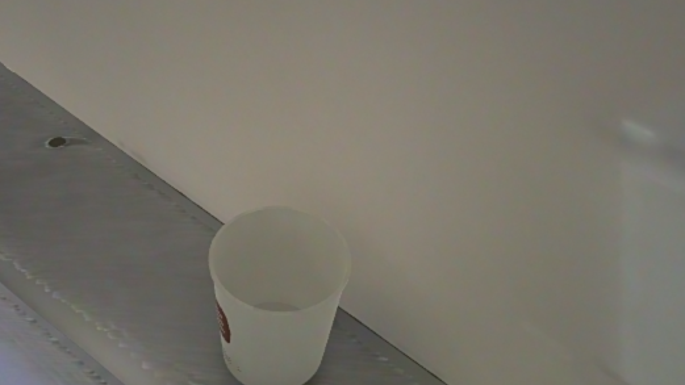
The physical length of the white paper cup comes to roughly 3.9 inches.
A grasp on the white paper cup requires a jaw opening of about 2.6 inches.
From the viewpoint of this photo, the white paper cup is 13.0 inches away.
